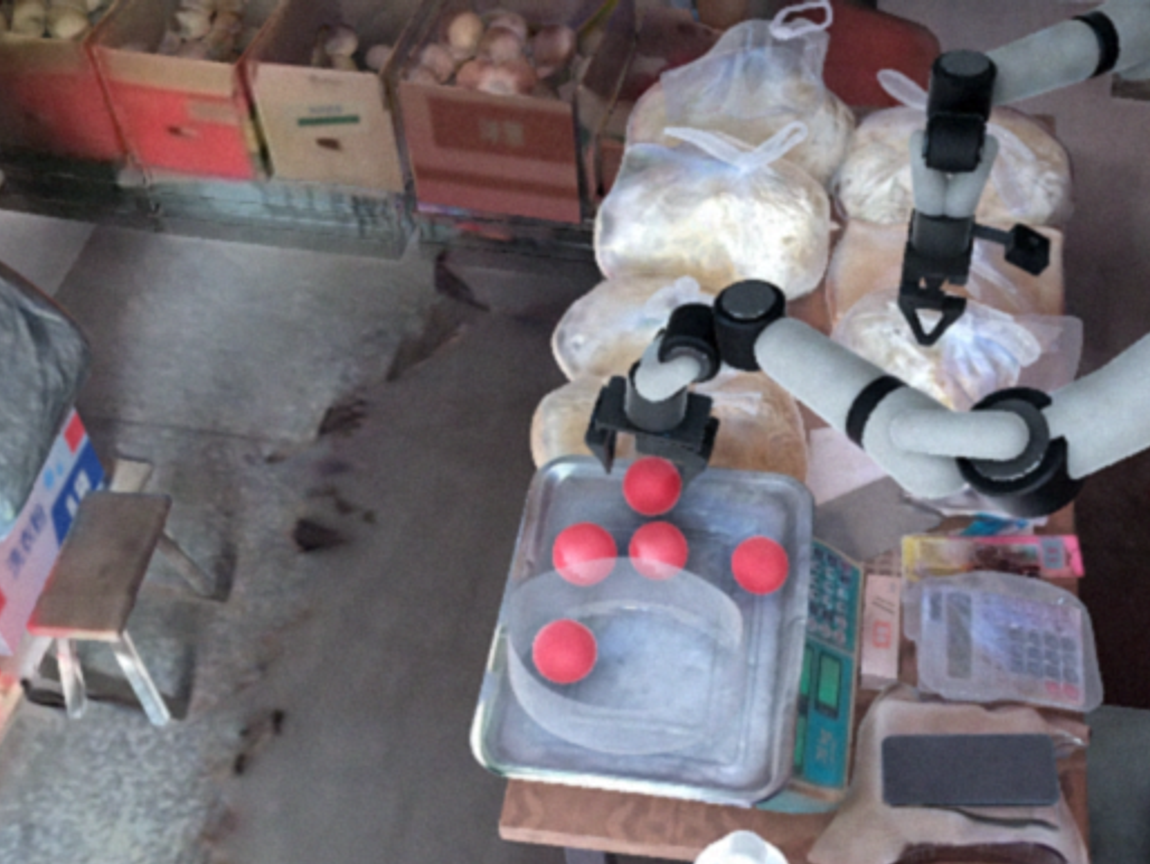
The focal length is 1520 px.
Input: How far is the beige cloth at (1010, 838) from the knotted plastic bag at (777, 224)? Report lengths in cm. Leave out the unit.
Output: 82
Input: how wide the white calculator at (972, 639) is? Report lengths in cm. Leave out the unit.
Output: 19
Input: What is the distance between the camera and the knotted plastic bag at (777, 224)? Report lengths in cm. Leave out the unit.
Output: 185
